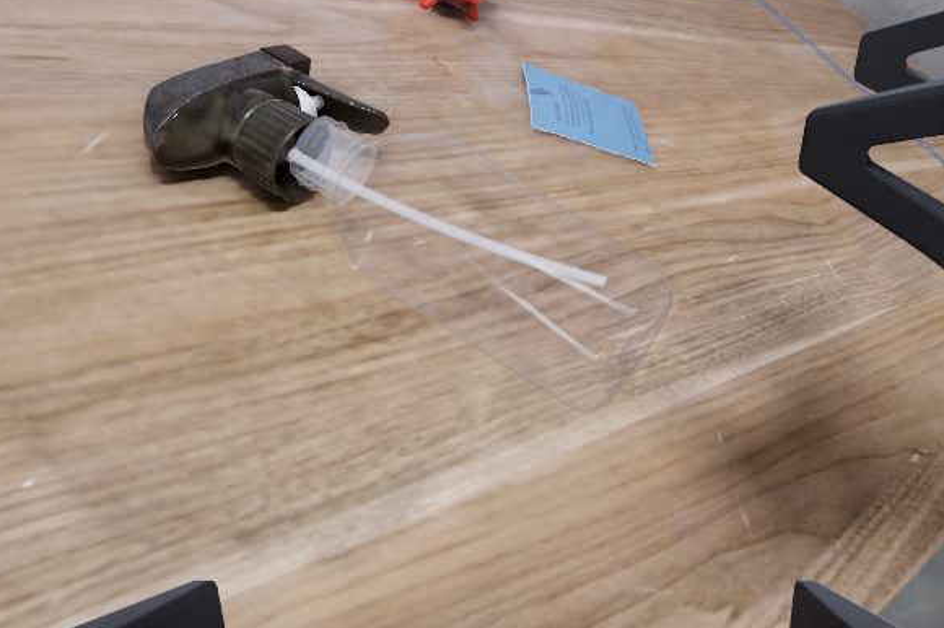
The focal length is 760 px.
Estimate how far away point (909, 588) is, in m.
1.075
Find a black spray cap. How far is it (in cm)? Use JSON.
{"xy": [199, 127], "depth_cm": 26.4}
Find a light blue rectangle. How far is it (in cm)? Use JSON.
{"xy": [554, 111], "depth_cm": 42.8}
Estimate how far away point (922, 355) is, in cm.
44.0
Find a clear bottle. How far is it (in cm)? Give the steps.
Position in the image: (542, 308)
Endpoints: (299, 137), (643, 357)
Size in the image = √((643 - 299)² + (357 - 137)²) = 408 px
Actual size ≈ 14.0 cm
Distance = focal length × actual size / size in the image = 760 × 14.0 / 408 = 26.1 cm
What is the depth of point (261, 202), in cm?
28.8
